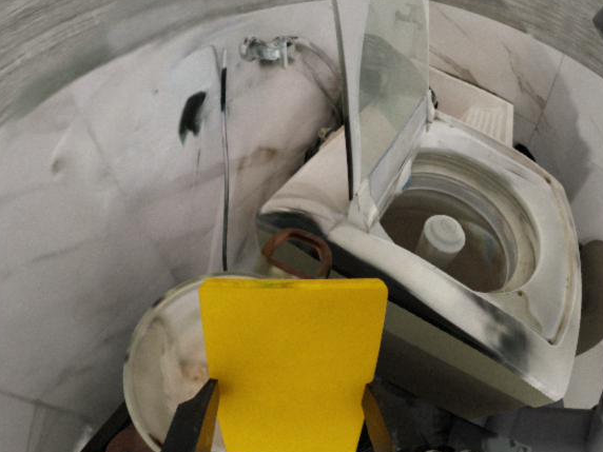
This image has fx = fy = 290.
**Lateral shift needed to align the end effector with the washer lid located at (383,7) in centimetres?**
Right: 11.7 centimetres

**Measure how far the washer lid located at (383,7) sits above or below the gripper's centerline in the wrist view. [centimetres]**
Up: 30.4 centimetres

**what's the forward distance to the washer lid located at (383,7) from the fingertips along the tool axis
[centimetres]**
17.9 centimetres

